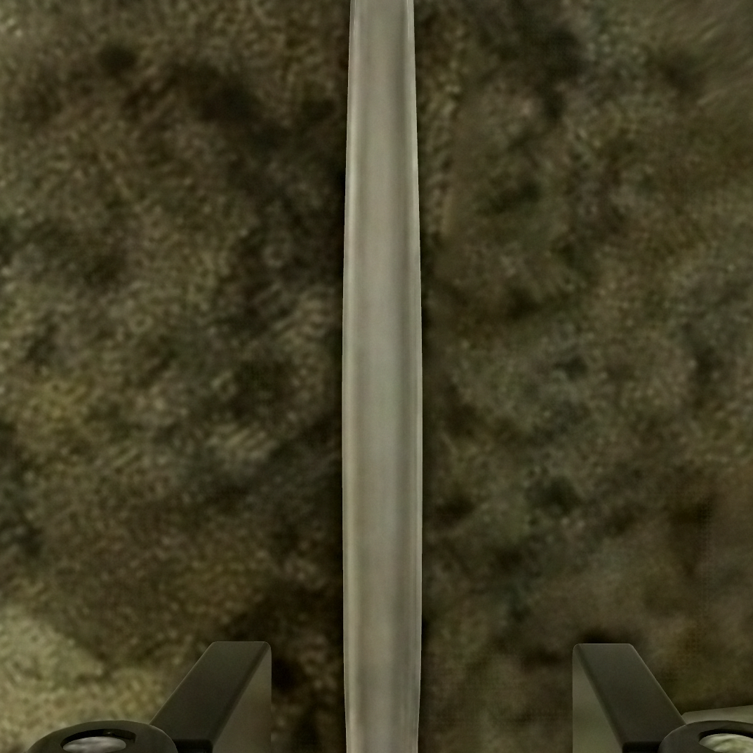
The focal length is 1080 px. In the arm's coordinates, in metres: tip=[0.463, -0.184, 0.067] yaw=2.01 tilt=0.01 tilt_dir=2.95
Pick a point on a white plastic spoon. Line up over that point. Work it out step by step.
White plastic spoon: pixel (389, 345)
Where the gripper would land: (424, 676)
Gap right in the picture: about -0.004 m
Gap up in the picture: about 0.045 m
Picture right, in the arm's axes = (cos(yaw), sin(yaw)) = (cos(2.01), sin(2.01)) = (-0.425, 0.905)
Picture up, in the arm's axes = (-sin(yaw), cos(yaw)) = (-0.905, -0.425)
Move = gap right * picture right + gap up * picture up = -0.004 * (-0.425, 0.905) + 0.045 * (-0.905, -0.425) = (-0.039, -0.023) m
Target = tip + move = (0.463, -0.184) + (-0.039, -0.023) = (0.424, -0.207) m
Length of the move = sqrt((-0.039)^2 + (-0.023)^2) = 0.045 m
Lined up before the move (within 0.02 m)? 0.045 >= 0.02, so no
